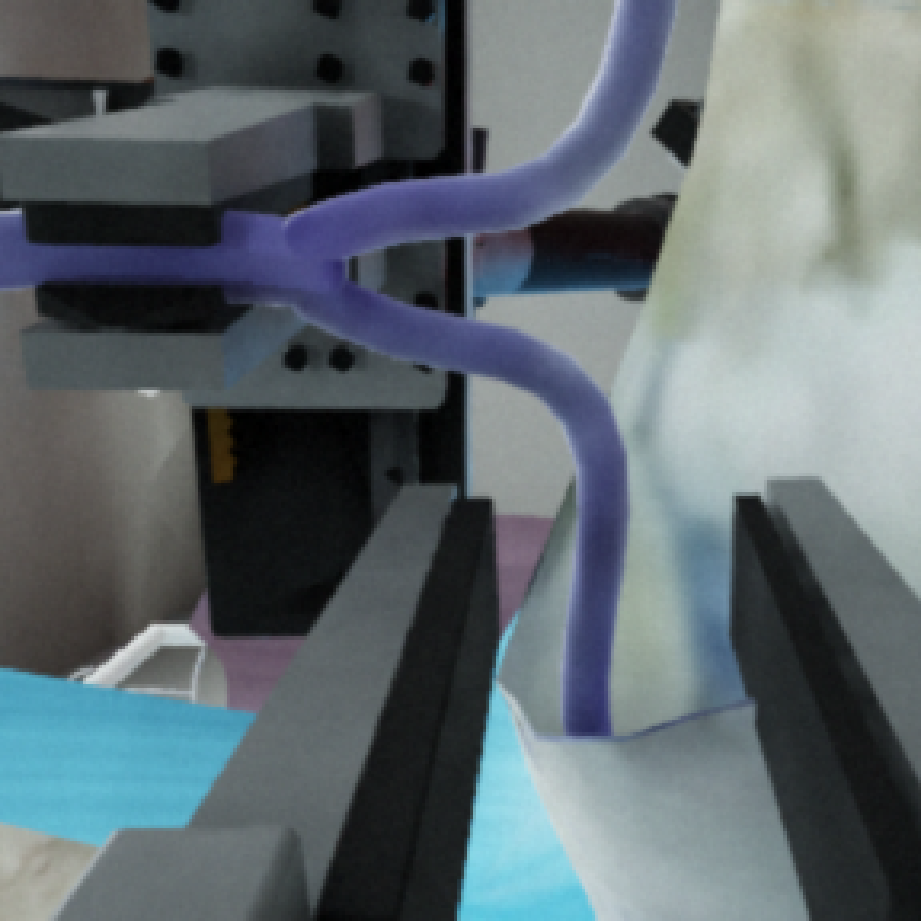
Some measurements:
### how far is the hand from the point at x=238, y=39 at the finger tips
9.6 centimeters

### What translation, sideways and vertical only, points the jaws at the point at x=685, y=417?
0.9 centimeters right; 0.2 centimeters up

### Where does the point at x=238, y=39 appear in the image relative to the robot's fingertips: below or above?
above

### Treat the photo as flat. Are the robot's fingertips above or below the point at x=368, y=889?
above

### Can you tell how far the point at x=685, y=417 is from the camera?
11.6 centimeters

